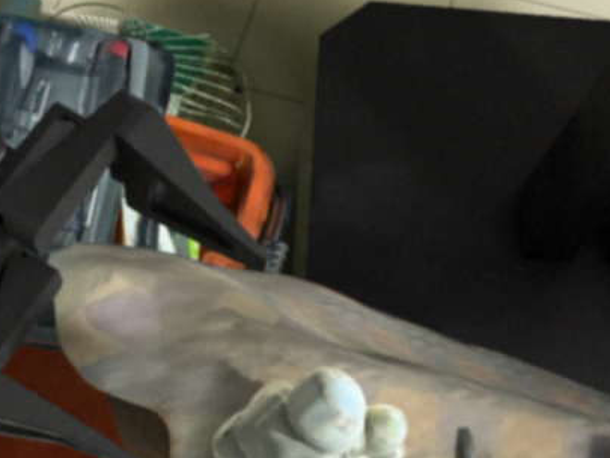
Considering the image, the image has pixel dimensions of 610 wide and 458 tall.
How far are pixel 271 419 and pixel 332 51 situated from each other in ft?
2.691

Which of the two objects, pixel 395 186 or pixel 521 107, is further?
pixel 521 107

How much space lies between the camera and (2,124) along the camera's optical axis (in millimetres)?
654

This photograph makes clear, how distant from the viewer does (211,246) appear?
0.347 metres

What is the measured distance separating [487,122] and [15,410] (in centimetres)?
80.6

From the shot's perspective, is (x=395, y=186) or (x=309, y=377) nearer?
(x=309, y=377)

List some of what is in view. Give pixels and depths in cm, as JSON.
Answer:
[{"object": "white statue", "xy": [321, 446], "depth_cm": 23.6}]

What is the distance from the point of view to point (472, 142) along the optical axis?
97.9 cm

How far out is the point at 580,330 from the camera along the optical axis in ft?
2.914

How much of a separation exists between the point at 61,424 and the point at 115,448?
0.022 metres

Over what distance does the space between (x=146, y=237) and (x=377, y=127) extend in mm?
384

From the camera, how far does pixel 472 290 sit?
0.896 metres

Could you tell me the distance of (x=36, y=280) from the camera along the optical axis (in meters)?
0.331

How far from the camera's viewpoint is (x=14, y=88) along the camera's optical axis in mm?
662

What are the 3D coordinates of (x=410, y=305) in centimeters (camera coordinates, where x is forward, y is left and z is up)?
(88.0, -11.0, -8.0)

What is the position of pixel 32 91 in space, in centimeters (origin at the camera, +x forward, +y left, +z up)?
(68.3, 23.2, 11.8)

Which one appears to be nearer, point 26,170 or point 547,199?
point 26,170

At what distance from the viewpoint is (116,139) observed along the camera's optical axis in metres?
0.313
